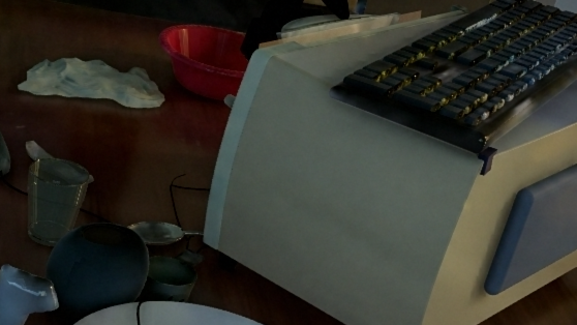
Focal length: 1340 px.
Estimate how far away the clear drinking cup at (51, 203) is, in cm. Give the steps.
Physical span: about 7.6 cm
Opposite edges: (41, 244), (62, 159)
Span in the image = sqrt((62 - 41)^2 + (244 - 159)^2) = 88 px
Distance = focal length * physical span / span in the image = 1340 * 7.6 / 88 = 115.7 cm
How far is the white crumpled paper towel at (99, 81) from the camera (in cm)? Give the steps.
Physical span: about 14.8 cm
Opposite edges: (26, 72), (158, 89)
Span in the image = sqrt((158 - 26)^2 + (89 - 72)^2) = 133 px
Distance = focal length * physical span / span in the image = 1340 * 14.8 / 133 = 149.1 cm
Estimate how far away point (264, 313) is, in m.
1.129
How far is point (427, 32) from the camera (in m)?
1.246
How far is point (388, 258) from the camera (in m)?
1.048
